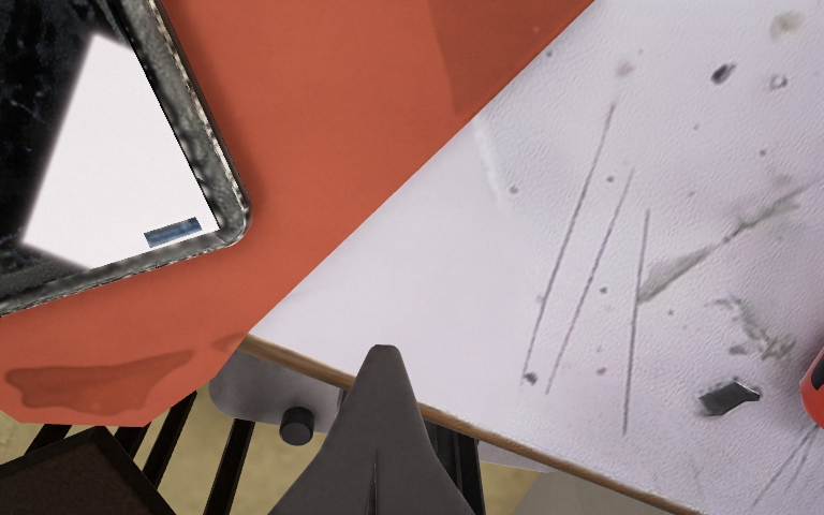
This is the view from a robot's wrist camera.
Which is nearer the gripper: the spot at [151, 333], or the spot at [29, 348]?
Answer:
The spot at [151, 333].
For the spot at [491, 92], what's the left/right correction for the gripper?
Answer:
Right by 0.9 inches.
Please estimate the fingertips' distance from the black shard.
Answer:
4.7 inches.
